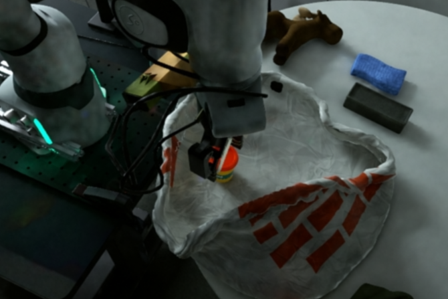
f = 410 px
<question>width of the dark rectangular block?
A) 0.026m B) 0.057m</question>
<answer>B</answer>
<question>Give an estimate of the overall length of the dark rectangular block.
A) 0.316m B) 0.198m C) 0.125m</question>
<answer>C</answer>
